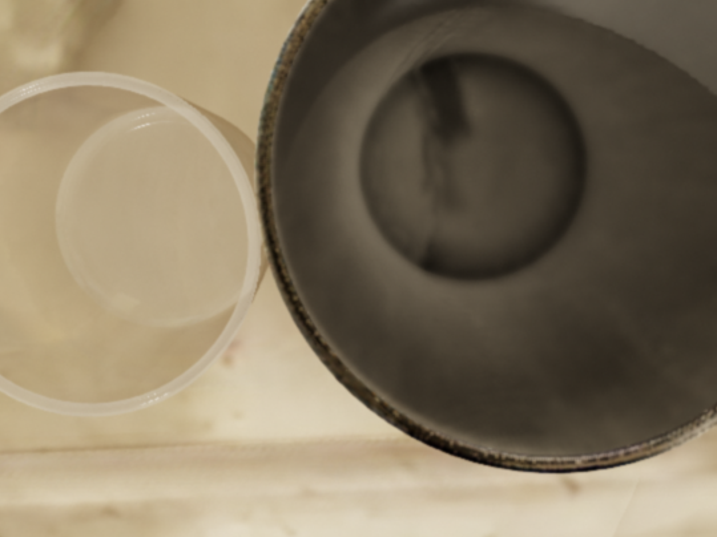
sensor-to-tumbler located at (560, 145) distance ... 36 cm.
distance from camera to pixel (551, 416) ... 23 cm.
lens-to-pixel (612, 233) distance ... 32 cm.
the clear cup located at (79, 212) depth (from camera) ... 37 cm.
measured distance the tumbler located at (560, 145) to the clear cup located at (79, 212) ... 13 cm.
